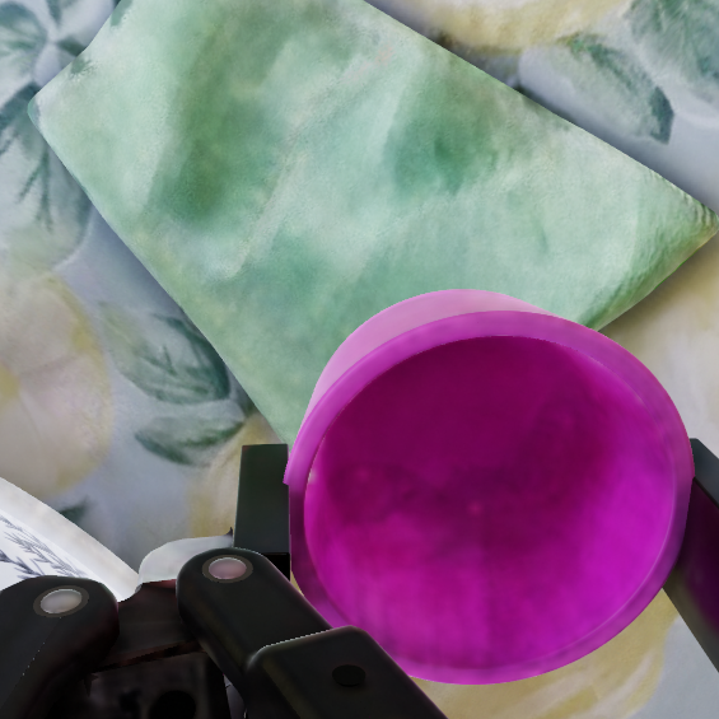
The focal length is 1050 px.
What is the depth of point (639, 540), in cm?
15.9
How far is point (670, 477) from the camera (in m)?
0.151
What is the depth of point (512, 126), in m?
0.262
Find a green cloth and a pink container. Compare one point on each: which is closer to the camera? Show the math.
Green cloth: pixel (340, 197), depth ≈ 26.8 cm
Pink container: pixel (480, 563), depth ≈ 18.1 cm
Comparison: 18.1 < 26.8
Answer: pink container
